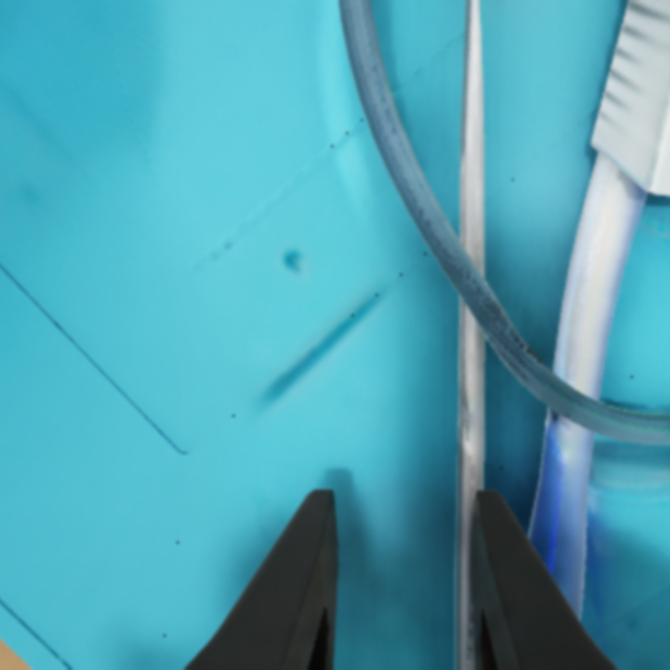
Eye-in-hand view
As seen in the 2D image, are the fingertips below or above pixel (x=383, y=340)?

below

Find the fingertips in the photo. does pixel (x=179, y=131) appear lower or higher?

higher

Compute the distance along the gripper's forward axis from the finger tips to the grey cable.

around 1.1 cm

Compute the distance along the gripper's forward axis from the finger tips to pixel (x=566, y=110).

around 3.4 cm

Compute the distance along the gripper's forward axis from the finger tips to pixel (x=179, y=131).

around 3.2 cm

